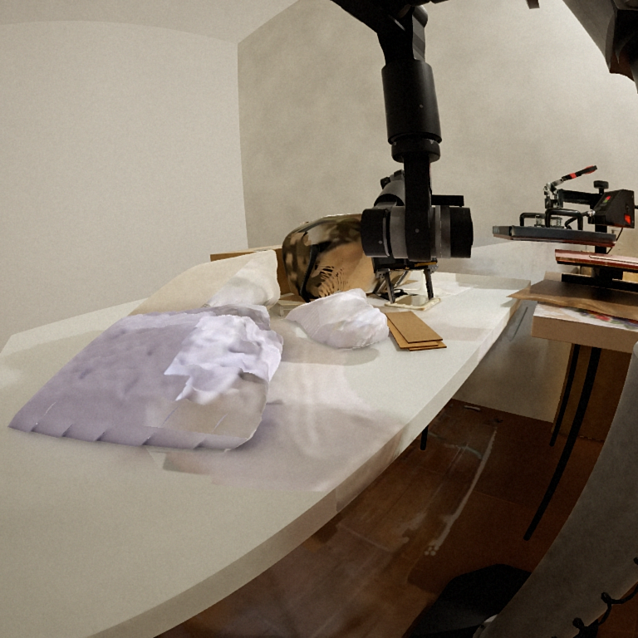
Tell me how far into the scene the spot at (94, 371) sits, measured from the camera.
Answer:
~34.0 cm
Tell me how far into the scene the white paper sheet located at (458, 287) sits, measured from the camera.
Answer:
~93.9 cm
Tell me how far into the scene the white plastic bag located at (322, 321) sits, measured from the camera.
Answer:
~58.8 cm
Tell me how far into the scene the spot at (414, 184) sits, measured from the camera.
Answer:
~39.7 cm
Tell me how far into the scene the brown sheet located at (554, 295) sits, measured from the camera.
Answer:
~67.8 cm
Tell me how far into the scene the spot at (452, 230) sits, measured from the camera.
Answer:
~38.2 cm
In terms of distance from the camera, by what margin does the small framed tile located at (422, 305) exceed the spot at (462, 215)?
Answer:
~35.8 cm
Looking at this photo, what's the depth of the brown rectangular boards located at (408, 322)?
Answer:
~60.2 cm
